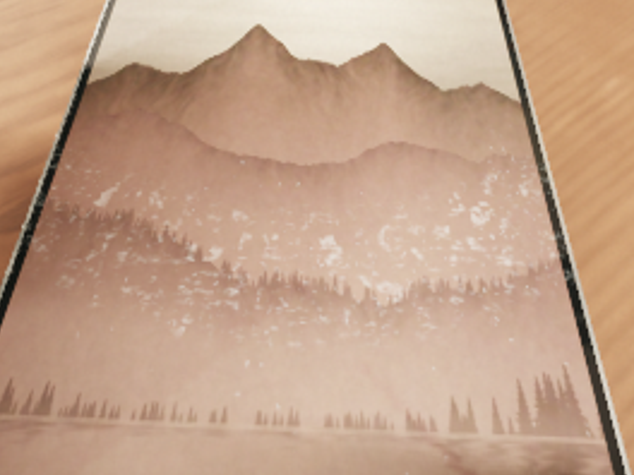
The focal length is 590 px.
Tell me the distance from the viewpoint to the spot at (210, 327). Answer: ~7.7 cm
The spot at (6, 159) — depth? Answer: ~14.6 cm
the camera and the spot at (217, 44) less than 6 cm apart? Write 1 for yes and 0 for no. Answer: 0
